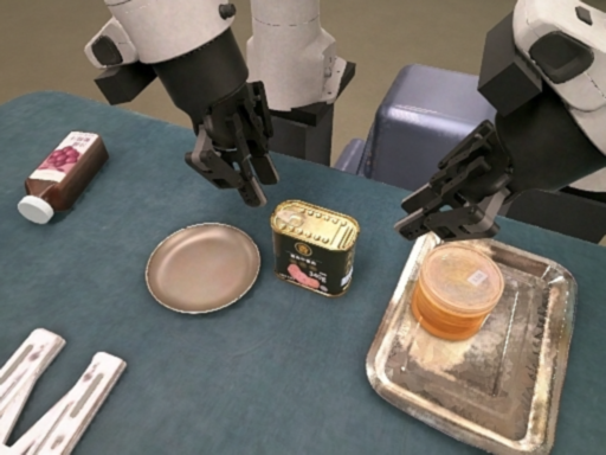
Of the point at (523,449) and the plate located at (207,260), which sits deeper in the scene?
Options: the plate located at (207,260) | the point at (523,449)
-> the plate located at (207,260)
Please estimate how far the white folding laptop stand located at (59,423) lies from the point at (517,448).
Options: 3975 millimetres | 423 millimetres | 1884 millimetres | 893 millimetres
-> 423 millimetres
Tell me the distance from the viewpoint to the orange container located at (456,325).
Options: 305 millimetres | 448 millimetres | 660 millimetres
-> 448 millimetres
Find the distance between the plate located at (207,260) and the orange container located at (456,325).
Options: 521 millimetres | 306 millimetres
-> 306 millimetres
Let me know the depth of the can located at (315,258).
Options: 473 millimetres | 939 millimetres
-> 473 millimetres
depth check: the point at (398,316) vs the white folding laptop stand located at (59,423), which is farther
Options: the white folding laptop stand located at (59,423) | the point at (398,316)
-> the point at (398,316)
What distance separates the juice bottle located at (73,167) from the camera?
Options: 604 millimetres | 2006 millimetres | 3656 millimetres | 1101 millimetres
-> 604 millimetres
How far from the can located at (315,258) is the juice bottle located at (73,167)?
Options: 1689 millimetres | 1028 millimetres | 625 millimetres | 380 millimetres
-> 380 millimetres
